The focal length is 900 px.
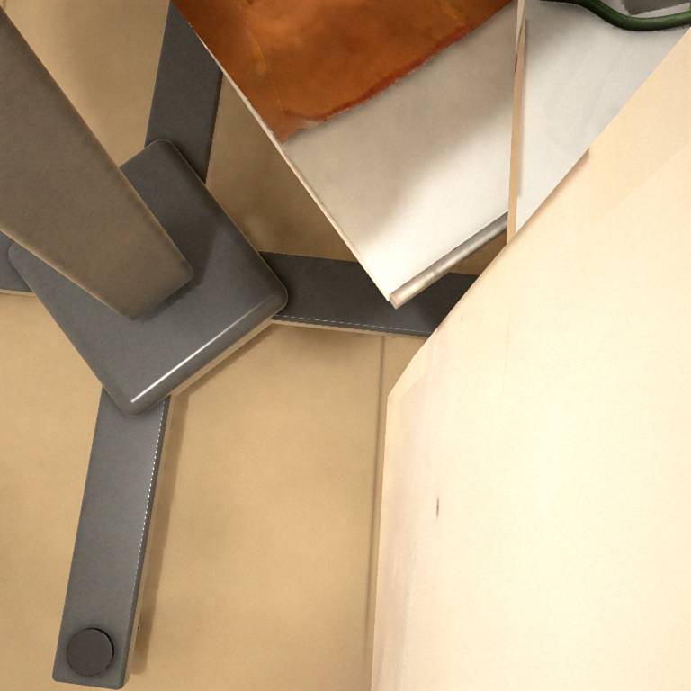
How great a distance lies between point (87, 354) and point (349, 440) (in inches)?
14.86

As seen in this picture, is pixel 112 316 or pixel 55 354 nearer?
pixel 112 316

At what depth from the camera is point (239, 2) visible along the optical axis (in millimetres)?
624

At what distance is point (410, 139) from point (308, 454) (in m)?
0.72

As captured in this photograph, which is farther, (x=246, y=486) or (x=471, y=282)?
(x=246, y=486)

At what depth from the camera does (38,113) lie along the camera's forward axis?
557mm

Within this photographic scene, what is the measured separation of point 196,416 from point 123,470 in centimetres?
16.4

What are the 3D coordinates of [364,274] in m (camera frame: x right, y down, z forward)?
(0.025, -0.092, 1.165)

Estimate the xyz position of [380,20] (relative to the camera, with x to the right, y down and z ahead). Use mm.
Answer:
(24, -226, 622)

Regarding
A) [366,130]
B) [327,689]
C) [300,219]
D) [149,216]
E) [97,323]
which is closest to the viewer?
[366,130]

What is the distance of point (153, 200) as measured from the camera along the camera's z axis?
3.775 ft

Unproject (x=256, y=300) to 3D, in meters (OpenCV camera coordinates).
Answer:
(-0.112, -0.056, 1.133)

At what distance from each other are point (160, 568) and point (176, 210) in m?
0.49

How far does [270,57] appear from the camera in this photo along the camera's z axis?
618 millimetres

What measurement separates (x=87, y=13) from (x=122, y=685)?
957 mm

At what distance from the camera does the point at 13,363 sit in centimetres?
127.3

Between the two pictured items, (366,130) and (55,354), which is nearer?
(366,130)

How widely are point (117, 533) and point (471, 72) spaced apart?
0.75 meters

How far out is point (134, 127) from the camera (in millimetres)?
1324

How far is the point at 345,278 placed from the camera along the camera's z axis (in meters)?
1.16

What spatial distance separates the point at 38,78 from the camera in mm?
528

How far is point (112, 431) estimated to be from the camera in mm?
1135

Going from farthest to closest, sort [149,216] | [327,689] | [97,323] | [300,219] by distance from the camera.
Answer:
1. [300,219]
2. [327,689]
3. [97,323]
4. [149,216]
